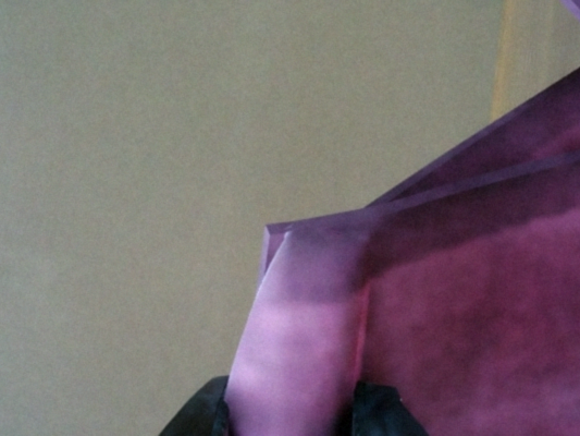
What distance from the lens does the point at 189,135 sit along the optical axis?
397 millimetres

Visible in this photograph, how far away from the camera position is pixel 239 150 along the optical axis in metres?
0.407

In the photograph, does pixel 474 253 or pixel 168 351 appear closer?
pixel 474 253

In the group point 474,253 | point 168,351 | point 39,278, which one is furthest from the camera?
point 168,351

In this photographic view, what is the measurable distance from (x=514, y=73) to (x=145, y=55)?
19.2cm

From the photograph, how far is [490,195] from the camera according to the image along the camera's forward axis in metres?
0.112

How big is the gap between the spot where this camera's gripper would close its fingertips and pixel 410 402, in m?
0.019

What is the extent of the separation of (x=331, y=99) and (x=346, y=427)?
340 millimetres

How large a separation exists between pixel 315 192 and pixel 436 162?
0.291 metres

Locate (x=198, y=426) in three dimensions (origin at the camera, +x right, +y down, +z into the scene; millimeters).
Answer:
(-9, 20, 82)

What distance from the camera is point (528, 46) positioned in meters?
0.430

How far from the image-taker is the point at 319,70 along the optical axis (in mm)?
417

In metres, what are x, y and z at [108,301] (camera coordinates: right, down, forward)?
(-0.085, 0.039, 0.392)

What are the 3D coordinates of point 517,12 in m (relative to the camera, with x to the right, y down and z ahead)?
(0.119, -0.107, 0.440)

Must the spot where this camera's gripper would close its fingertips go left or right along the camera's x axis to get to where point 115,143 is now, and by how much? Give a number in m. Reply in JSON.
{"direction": "left", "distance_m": 0.081}

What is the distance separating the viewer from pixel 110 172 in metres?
0.386

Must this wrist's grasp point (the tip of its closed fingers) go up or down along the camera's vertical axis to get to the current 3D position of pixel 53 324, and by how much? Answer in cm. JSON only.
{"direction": "down", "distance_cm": 2.5}

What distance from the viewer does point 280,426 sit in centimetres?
8.3

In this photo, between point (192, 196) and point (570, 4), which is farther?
point (192, 196)

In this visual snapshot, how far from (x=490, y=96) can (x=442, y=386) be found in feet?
1.197

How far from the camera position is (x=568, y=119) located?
0.142 metres

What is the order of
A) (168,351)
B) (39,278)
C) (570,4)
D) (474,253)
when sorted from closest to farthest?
(474,253) → (570,4) → (39,278) → (168,351)

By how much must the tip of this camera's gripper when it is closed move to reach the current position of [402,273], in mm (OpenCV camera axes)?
(13, -17, 6)

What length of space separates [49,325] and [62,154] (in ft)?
0.258

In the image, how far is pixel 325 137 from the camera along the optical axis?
42.3cm

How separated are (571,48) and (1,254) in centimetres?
28.1

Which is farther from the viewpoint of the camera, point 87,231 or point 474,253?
point 87,231
